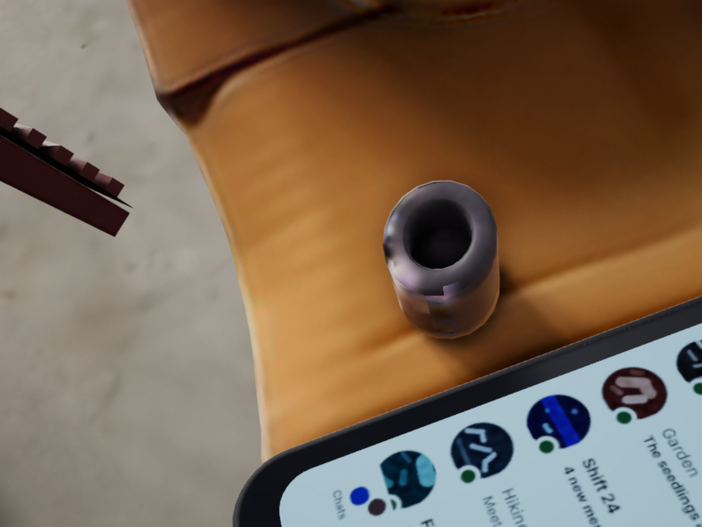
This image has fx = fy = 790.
**Question:** In this image, which is closer: the spot at pixel (376, 54) or the socket seen at (428, 266)?
**Answer:** the socket seen at (428, 266)

**Question:** farther from camera: the spot at pixel (202, 95) or the spot at pixel (627, 349)?
**Answer:** the spot at pixel (202, 95)

**Question:** If I drew a straight line from the socket seen at (428, 266) to the spot at pixel (202, 95), how long would it be (centimetres)?
**Answer:** 9.1 centimeters

**Question:** What is the depth value of the spot at pixel (278, 109) (centimetres)?
**Answer:** 20.5 centimeters

